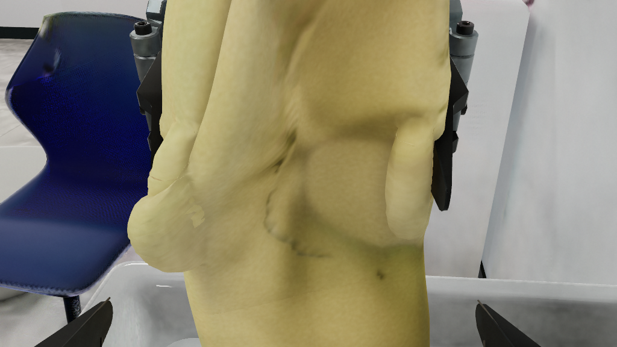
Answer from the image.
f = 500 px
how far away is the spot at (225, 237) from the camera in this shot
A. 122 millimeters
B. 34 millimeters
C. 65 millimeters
A. 122 millimeters

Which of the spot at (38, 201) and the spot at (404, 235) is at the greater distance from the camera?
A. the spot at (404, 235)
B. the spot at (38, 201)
B. the spot at (38, 201)

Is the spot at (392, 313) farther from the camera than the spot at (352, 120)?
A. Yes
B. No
A. Yes

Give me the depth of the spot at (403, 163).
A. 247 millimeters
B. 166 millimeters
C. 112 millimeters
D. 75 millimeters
C. 112 millimeters

